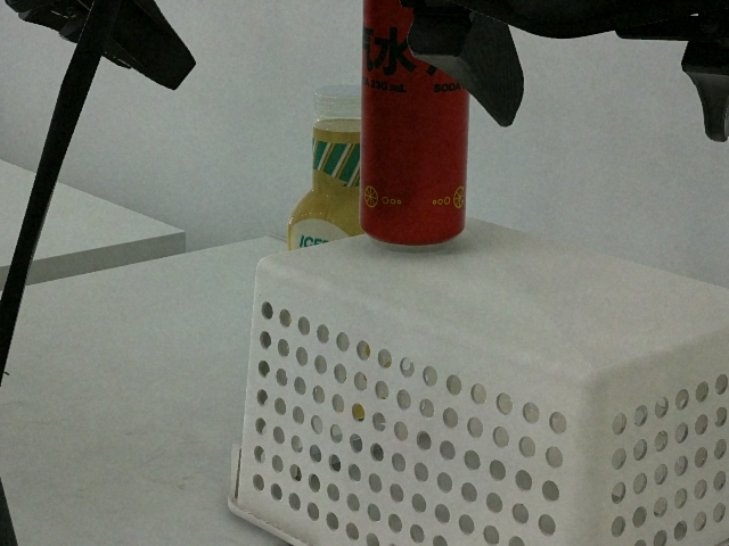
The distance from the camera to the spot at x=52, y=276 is 133 centimeters.
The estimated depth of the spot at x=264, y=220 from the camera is 140 centimeters.
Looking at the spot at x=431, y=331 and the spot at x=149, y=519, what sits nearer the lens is the spot at x=431, y=331.
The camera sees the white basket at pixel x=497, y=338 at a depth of 71 centimeters.
